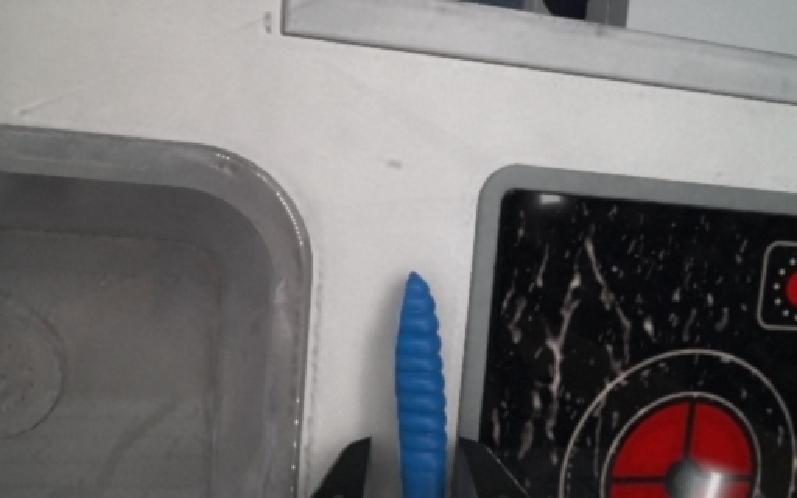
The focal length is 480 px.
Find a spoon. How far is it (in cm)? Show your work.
Location: (408, 350)
Opposite edges: (393, 386), (445, 383)
Apparent size = √((445 − 393)² + (386 − 383)²) = 52 px
Real size ≈ 1.5 cm
Depth = focal length × real size / apparent size = 480 × 1.5 / 52 = 13.8 cm
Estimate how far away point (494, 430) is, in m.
0.16
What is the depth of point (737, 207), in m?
0.17
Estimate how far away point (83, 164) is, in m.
0.13
